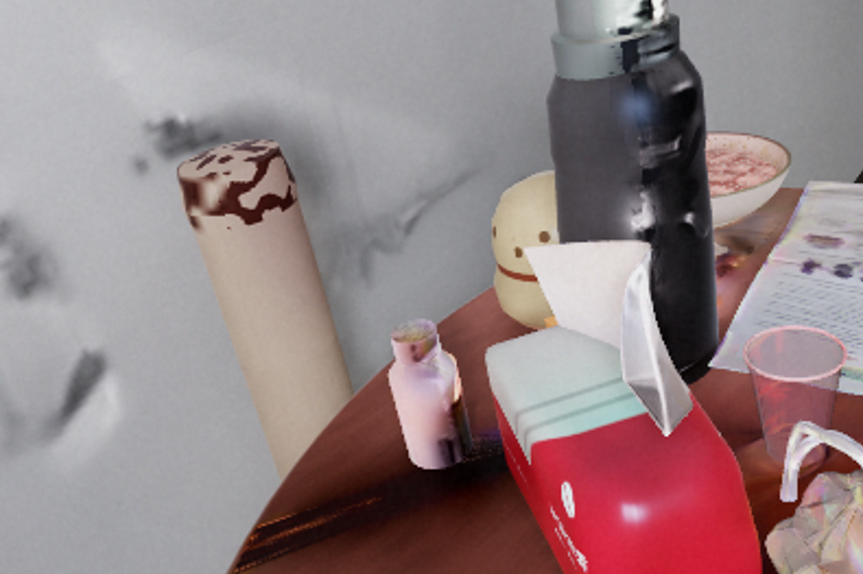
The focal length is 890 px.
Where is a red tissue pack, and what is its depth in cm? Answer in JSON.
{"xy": [649, 529], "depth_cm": 44.0}
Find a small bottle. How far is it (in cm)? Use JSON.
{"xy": [429, 437], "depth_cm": 61.4}
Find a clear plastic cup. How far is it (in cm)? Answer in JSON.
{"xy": [787, 374], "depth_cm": 58.6}
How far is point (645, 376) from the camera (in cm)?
46.3
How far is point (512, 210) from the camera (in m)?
0.74
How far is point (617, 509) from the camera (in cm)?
44.1
